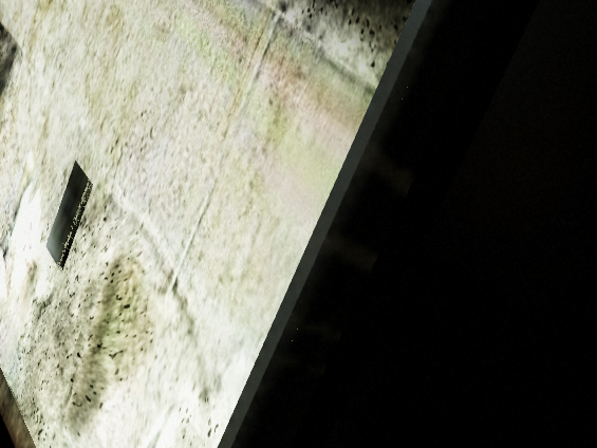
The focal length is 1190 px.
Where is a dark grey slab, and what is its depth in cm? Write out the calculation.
Position in the image: (64, 223)
Edges: (53, 260), (84, 172)
Apparent size = √((84 − 53)² + (260 − 172)²) = 93 px
Actual size ≈ 11.6 cm
Depth = focal length × actual size ÷ apparent size = 1190 × 11.6 ÷ 93 = 148.4 cm
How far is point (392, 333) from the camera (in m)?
0.919
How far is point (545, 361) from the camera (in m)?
0.780
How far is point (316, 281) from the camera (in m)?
0.945
